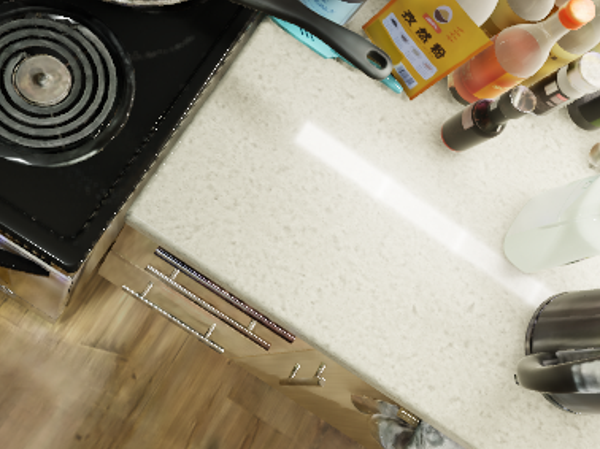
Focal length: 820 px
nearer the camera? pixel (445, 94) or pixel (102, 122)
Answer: pixel (102, 122)
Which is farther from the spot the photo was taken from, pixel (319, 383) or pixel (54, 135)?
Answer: pixel (319, 383)
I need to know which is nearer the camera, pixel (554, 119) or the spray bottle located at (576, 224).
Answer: the spray bottle located at (576, 224)
